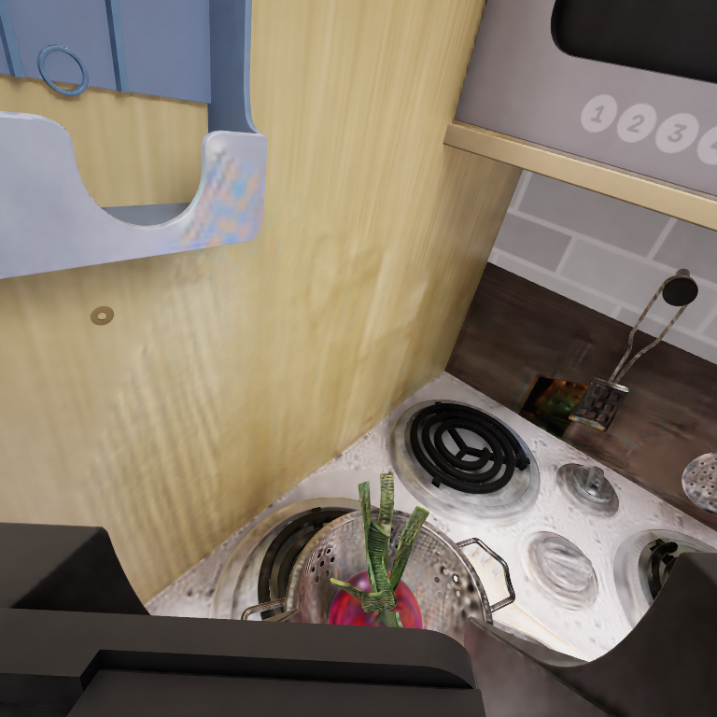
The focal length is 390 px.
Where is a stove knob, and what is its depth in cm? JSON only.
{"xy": [579, 572], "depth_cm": 27.0}
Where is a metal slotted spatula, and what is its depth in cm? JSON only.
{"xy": [595, 420], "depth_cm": 32.4}
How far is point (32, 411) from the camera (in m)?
0.12
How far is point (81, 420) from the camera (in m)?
0.13
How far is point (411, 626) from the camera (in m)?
0.19
